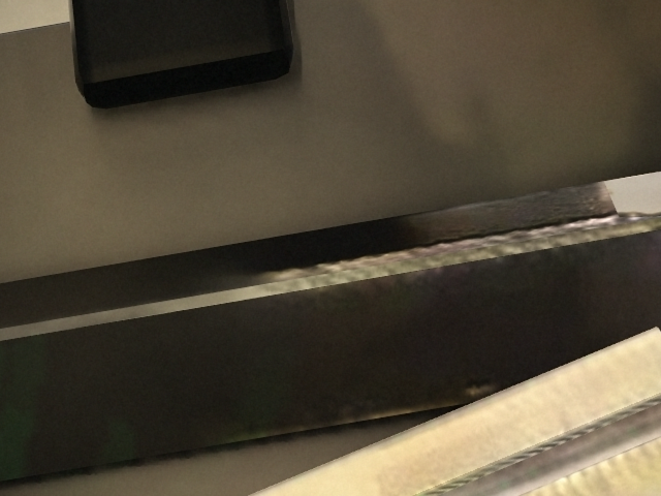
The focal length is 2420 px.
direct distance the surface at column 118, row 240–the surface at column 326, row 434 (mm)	77
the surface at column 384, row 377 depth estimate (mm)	563
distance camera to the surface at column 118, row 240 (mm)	601
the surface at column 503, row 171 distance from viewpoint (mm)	599
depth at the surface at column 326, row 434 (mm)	568
